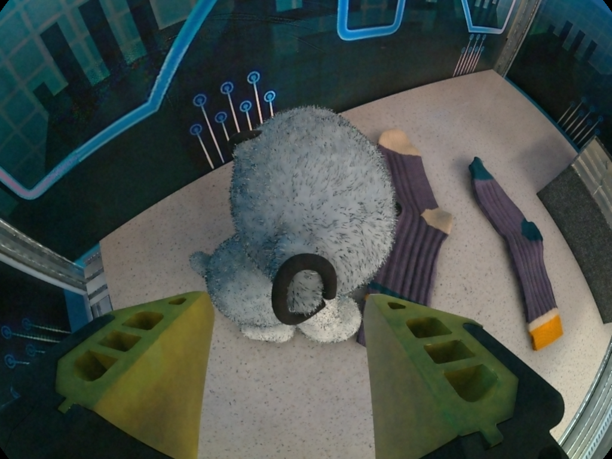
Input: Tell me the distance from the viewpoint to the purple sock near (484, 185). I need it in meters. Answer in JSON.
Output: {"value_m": 0.333}
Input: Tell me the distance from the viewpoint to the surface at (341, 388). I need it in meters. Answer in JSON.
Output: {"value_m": 0.247}
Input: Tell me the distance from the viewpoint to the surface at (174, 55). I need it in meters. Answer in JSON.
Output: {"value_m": 0.202}
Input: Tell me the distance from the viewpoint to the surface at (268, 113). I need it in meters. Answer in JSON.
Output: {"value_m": 0.348}
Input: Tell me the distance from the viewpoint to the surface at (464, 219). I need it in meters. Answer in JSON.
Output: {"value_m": 0.334}
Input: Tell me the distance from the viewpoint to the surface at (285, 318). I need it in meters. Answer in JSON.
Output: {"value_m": 0.104}
